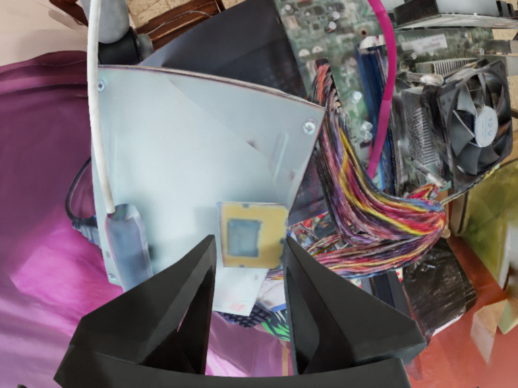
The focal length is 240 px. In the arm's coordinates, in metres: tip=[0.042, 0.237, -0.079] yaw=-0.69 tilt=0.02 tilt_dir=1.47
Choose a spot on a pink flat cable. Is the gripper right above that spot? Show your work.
Pink flat cable: at (390, 42)
Where the gripper would land: (250, 230)
Gap right in the picture ≈ 0.075 m
Gap up in the picture ≈ 0.105 m
Picture right, in the arm's axes = (cos(yaw), sin(yaw)) = (cos(-0.69), sin(-0.69)) = (0.771, -0.637)
Picture up, in the arm's axes = (-sin(yaw), cos(yaw)) = (0.637, 0.771)
Move = gap right × picture right + gap up × picture up = 0.075 × (0.771, -0.637) + 0.105 × (0.637, 0.771) = (0.125, 0.033) m
Goal = tip + move = (0.042, 0.237) + (0.125, 0.033) = (0.167, 0.270) m
Distance to move = √(0.125² + 0.033²) = 0.129 m
Lined up (within 0.02 m)? 0.129 ≥ 0.02, so no
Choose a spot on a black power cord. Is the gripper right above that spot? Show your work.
Black power cord: at (71, 213)
Where the gripper would land: (250, 230)
Gap right in the picture ≈ -0.152 m
Gap up in the picture ≈ -0.017 m (measured parallel to the ground, though from here the point appears above the landing spot)
Picture right, in the arm's axes = (cos(yaw), sin(yaw)) = (cos(-0.69), sin(-0.69)) = (0.771, -0.637)
Picture up, in the arm's axes = (-sin(yaw), cos(yaw)) = (0.637, 0.771)
Move = gap right × picture right + gap up × picture up = -0.152 × (0.771, -0.637) + (-0.017) × (0.637, 0.771) = (-0.128, 0.084) m
Goal = tip + move = (0.042, 0.237) + (-0.128, 0.084) = (-0.086, 0.321) m
Distance to move = √((-0.128)² + 0.084²) = 0.153 m
Lined up (within 0.02 m)? 0.153 ≥ 0.02, so no
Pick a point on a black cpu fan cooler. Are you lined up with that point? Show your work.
Black cpu fan cooler: at (458, 135)
Where the gripper would land: (250, 230)
Gap right in the picture ≈ 0.136 m
Gap up in the picture ≈ 0.058 m
Picture right, in the arm's axes = (cos(yaw), sin(yaw)) = (cos(-0.69), sin(-0.69)) = (0.771, -0.637)
Picture up, in the arm's axes = (-sin(yaw), cos(yaw)) = (0.637, 0.771)
Move = gap right × picture right + gap up × picture up = 0.136 × (0.771, -0.637) + 0.058 × (0.637, 0.771) = (0.142, -0.042) m
Goal = tip + move = (0.042, 0.237) + (0.142, -0.042) = (0.184, 0.195) m
Distance to move = √(0.142² + (-0.042)²) = 0.148 m
Lined up (within 0.02 m)? 0.148 ≥ 0.02, so no
